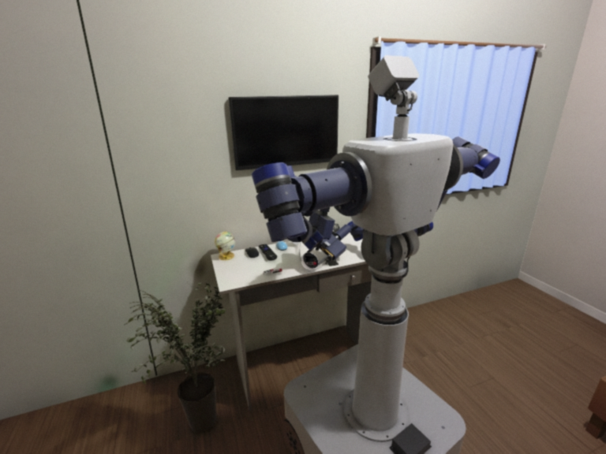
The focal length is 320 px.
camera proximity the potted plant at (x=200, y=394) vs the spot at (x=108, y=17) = the spot at (x=108, y=17)
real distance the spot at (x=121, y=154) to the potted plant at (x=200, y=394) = 1.16 m
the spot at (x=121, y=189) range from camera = 1.48 m
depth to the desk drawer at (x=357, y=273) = 1.62 m
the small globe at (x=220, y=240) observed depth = 1.58 m
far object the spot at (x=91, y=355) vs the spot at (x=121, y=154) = the spot at (x=91, y=355)
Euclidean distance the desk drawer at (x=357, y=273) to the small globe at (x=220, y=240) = 0.70 m
